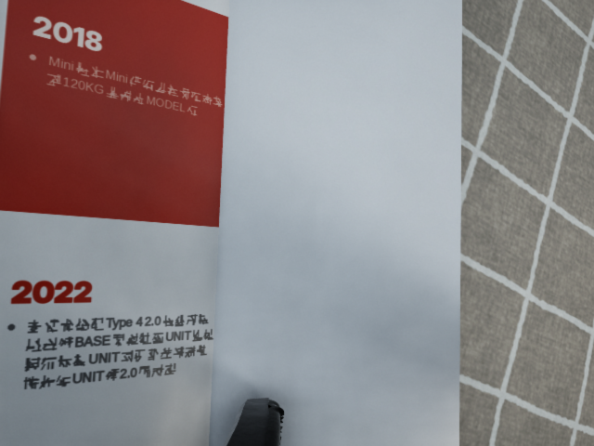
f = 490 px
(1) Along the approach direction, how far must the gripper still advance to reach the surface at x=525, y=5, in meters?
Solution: Moving straight along its axis, the tool tip reaches the level of the surface at x=525, y=5 after 0.108 m.
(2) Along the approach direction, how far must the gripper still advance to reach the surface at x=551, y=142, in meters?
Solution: Moving straight along its axis, the tool tip reaches the level of the surface at x=551, y=142 after 0.098 m.
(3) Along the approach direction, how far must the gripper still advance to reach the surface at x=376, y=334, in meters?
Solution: Moving straight along its axis, the tool tip reaches the level of the surface at x=376, y=334 after 0.013 m.
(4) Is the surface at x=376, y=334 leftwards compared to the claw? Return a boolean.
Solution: True
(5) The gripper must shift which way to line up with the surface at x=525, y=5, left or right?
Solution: Relative to the gripper, the surface at x=525, y=5 is on the right.
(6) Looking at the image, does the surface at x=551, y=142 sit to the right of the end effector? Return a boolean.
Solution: True
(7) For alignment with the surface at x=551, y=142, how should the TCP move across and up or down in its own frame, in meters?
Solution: In the gripper frame, pointing the fingers straight at the surface at x=551, y=142 calls for a shift of 0.076 m right and 0.060 m up.
